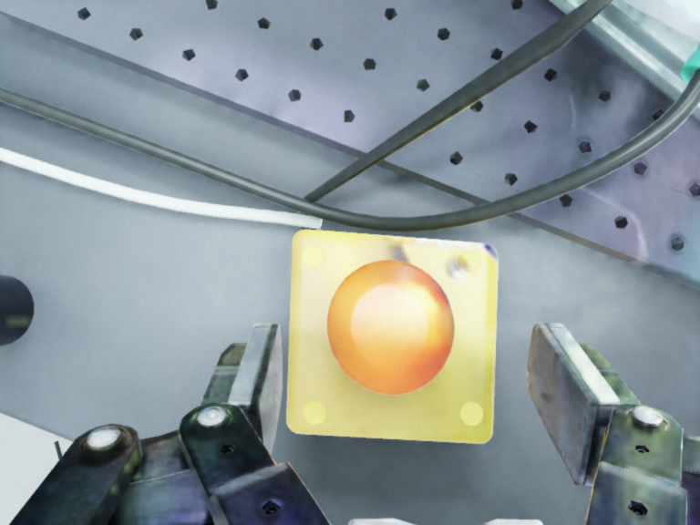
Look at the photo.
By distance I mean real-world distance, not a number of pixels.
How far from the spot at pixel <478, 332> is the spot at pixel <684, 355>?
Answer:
Approximately 4.6 inches
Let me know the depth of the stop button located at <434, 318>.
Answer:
Approximately 6.4 inches
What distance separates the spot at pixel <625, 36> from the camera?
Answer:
Approximately 9.7 inches
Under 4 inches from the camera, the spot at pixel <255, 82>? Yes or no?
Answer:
No
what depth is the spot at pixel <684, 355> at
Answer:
Approximately 9.8 inches
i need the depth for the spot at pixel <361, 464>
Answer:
Approximately 9.7 inches
